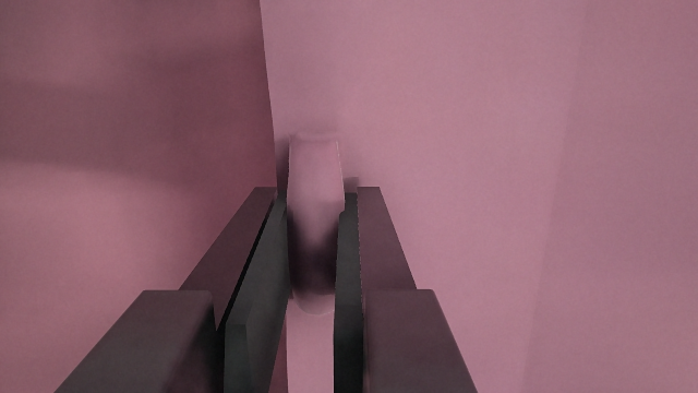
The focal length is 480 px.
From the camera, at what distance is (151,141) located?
0.119 m

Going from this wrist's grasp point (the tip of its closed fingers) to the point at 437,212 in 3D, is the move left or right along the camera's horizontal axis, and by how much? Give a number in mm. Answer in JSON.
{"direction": "right", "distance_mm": 26}

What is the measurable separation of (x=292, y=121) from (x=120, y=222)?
70 millimetres

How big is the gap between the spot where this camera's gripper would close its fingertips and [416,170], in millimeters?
25

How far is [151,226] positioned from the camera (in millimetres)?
129

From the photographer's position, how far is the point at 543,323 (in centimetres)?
14.3

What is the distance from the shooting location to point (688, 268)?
0.491ft

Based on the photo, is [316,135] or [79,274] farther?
[79,274]

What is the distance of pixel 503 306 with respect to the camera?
13.2 cm

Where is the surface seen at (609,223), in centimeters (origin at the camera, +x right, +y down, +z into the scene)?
(7.2, 0.7, 13.4)

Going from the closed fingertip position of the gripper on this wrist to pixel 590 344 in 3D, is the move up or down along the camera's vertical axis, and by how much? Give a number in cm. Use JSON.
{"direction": "down", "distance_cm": 4.1}

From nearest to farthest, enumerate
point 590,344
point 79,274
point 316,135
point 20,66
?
point 316,135, point 20,66, point 79,274, point 590,344

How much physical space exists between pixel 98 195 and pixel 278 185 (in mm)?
63

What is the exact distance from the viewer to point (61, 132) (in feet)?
0.377

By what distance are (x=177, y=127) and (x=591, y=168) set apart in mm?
105

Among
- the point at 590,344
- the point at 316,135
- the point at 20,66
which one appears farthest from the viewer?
the point at 590,344

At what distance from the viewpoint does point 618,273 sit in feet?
0.468

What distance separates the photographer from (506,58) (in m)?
0.102

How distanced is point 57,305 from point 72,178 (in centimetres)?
3.9

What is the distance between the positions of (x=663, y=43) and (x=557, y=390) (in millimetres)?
108

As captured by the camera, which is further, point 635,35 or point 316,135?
point 635,35

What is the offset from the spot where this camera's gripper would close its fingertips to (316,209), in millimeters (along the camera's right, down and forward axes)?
(1, -4, -14)

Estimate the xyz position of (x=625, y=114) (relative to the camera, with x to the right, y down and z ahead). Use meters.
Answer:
(0.069, -0.021, 0.120)

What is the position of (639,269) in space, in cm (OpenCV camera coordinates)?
(8.7, 2.2, 14.4)

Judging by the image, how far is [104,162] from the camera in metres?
0.119

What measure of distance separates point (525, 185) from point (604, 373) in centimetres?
8.5
